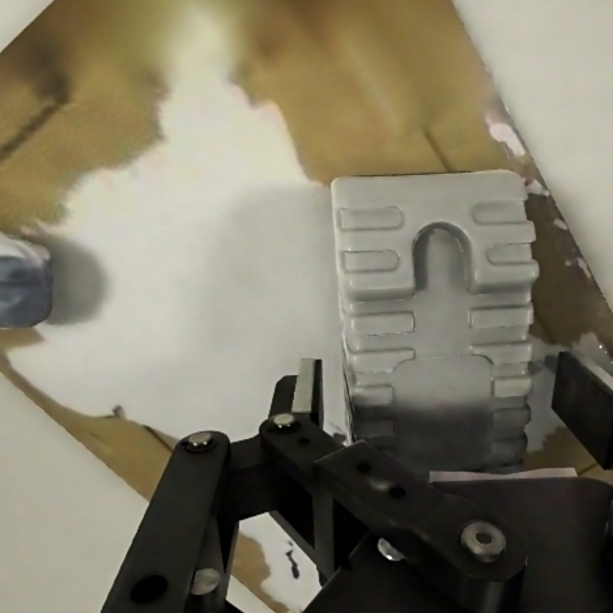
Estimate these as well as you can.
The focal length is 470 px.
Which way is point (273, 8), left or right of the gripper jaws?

Hmm, left.

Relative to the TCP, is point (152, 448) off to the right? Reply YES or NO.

NO

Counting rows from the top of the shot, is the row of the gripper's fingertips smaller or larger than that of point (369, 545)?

The row number is smaller for the gripper's fingertips.

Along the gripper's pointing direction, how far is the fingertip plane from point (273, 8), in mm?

About 21 mm.

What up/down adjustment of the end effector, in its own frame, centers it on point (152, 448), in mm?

43 mm down relative to the gripper axis.

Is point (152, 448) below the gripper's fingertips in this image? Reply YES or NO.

YES.

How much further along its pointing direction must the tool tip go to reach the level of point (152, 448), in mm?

Roughly 17 mm ahead of the tips.

